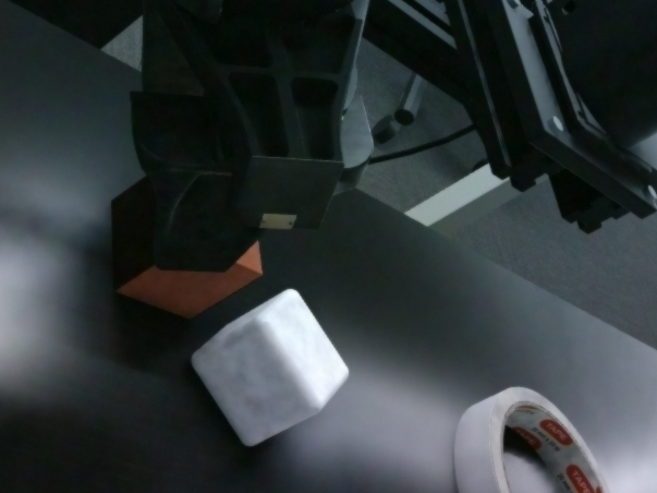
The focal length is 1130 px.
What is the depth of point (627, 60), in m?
0.611
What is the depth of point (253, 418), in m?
0.352
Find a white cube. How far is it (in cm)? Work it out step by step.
Position in the image: (294, 357)
Endpoints: (217, 404), (325, 334)
Size in pixels = √((325 − 217)² + (404 − 334)²) = 129 px
Physical size ≈ 4.1 cm
Distance = focal length × physical size / size in pixels = 1130 × 4.1 / 129 = 35.9 cm
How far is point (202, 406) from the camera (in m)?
0.355
